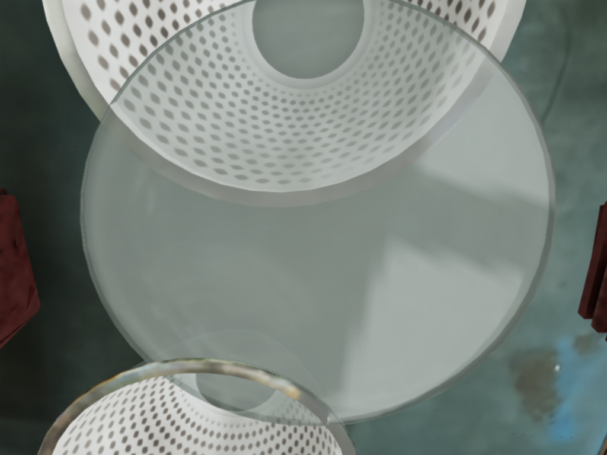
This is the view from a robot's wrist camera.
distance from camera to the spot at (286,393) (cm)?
That's 9.8 cm.
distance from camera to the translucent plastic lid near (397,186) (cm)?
That's 8.2 cm.
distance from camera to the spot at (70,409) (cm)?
That's 9.9 cm.
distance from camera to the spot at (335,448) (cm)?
That's 12.0 cm.
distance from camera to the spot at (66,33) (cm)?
That's 7.4 cm.
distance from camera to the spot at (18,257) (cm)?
That's 7.5 cm.
